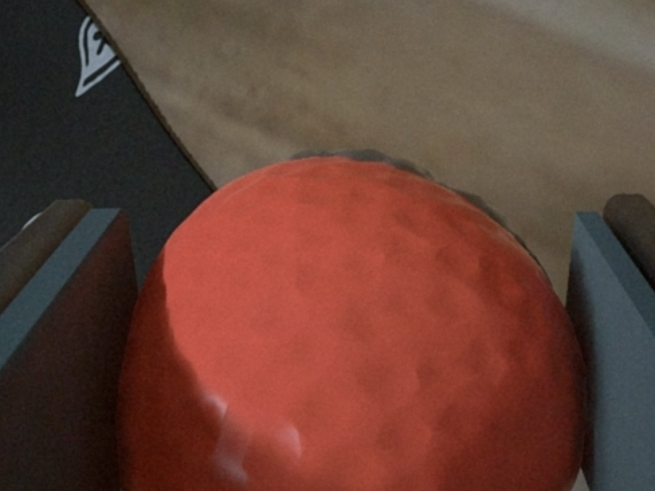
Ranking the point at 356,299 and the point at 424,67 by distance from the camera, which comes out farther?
point at 424,67
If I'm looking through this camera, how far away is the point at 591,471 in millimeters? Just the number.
67
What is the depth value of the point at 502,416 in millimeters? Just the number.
58
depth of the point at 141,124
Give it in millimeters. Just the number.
175
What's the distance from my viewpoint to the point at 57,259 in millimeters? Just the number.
64
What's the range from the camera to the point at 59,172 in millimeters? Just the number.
183
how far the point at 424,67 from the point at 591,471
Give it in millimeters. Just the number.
103
